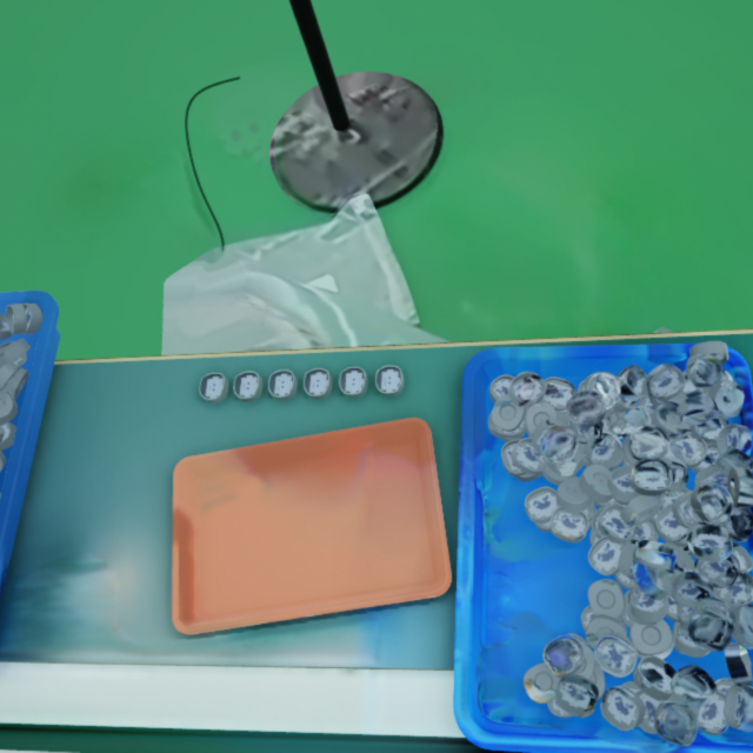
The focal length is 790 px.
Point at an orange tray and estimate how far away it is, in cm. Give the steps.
Pixel: (274, 546)
Edge pixels: (172, 545), (441, 504)
Size in pixels = sqrt((441 - 172)**2 + (545 - 504)**2) = 272 px
True size ~ 24.0 cm
Distance from the camera = focal length * true size / size in pixels = 790 * 24.0 / 272 = 69.7 cm
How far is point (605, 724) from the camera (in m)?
0.606
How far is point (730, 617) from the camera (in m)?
0.582
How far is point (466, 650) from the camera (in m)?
0.618
